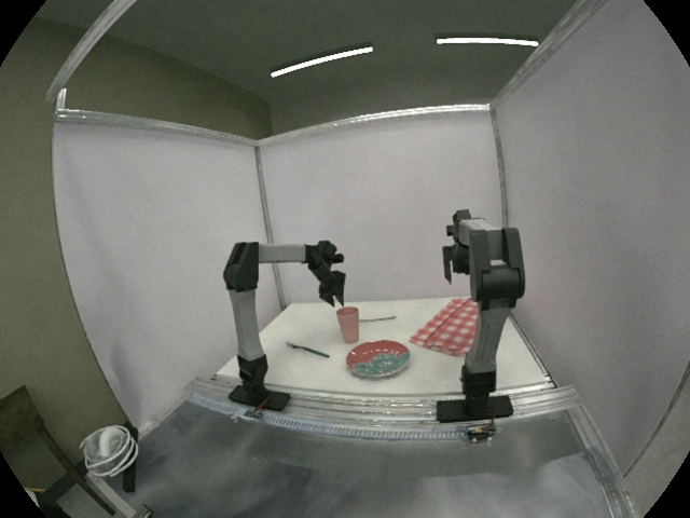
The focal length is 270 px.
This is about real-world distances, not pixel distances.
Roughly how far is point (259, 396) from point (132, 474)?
0.443 metres

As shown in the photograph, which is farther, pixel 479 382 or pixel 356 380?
pixel 356 380

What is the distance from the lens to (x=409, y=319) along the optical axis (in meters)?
1.139

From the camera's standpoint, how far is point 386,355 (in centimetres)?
88.8

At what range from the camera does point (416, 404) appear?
2.096ft

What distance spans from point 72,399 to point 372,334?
189.4 cm

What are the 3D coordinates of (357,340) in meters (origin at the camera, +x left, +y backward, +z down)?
(-0.048, -1.019, 0.314)

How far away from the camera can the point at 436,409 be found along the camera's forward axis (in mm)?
603

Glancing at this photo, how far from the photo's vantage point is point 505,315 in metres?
0.423

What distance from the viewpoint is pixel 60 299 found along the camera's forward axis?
3.221 feet

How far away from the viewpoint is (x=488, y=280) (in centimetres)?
40.1

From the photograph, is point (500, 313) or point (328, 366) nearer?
point (500, 313)

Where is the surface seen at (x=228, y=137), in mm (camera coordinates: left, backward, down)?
(533, -1077, -552)

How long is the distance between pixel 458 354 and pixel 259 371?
0.632 metres

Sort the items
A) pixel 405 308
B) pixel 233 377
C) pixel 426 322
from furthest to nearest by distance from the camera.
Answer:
pixel 405 308 → pixel 426 322 → pixel 233 377

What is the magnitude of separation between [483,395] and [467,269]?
0.373 meters

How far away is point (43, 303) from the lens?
33.68 inches
